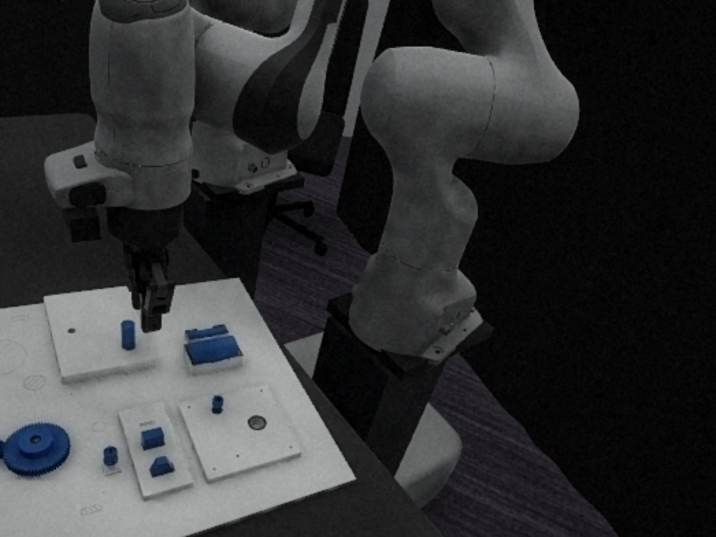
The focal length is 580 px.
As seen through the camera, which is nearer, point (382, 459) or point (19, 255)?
point (19, 255)

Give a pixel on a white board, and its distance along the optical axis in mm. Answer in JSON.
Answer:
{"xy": [100, 396], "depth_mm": 656}

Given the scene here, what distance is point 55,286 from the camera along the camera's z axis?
798mm

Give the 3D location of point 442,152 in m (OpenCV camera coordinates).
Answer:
(0.093, -0.126, 0.665)

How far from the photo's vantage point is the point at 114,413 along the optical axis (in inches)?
25.28

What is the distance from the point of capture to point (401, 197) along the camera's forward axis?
0.728 metres

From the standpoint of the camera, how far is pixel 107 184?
1.731 feet

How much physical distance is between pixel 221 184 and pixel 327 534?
69.9 centimetres

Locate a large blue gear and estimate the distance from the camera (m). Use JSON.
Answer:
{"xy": [49, 459], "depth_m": 0.567}

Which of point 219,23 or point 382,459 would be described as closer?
point 219,23

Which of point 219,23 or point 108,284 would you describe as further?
point 108,284

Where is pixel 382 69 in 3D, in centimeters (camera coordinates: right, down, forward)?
(2.5, -20.6, 63.6)

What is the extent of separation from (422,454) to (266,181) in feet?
2.389

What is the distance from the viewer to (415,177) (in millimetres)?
689

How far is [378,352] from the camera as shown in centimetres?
82.6

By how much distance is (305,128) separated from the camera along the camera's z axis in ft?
1.874

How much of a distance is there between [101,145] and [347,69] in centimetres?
188.3

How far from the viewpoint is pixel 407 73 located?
0.626m

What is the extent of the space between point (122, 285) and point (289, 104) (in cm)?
43.6
